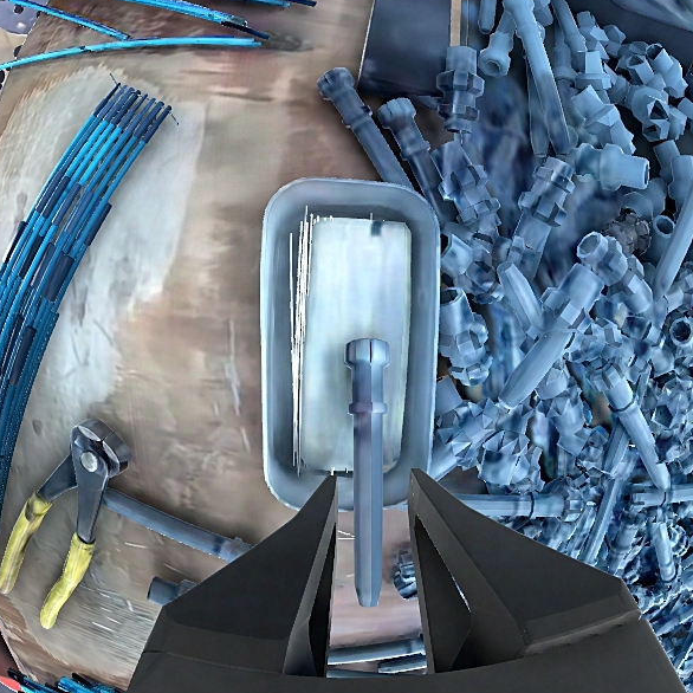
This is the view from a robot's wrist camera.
I want to know how far the blue-grey stem at (x=368, y=434) is from the camera.
A. 0.131 metres B. 0.277 metres

A

The spot at pixel (x=422, y=464) is how far from the camera?
A. 0.138 metres B. 0.210 metres C. 0.318 metres

A

Less than 0.09 metres between the lens and the spot at pixel (x=494, y=173)?
A. Yes B. No

B

Range to the spot at pixel (x=635, y=544)?
A. 0.157 metres B. 0.078 metres C. 0.315 metres

A

What's the depth of the spot at pixel (x=386, y=381) in this frame?
A. 0.153 metres B. 0.327 metres C. 0.698 metres

A

i need the depth for the spot at pixel (x=321, y=128)
A. 0.317 metres B. 0.159 metres

B

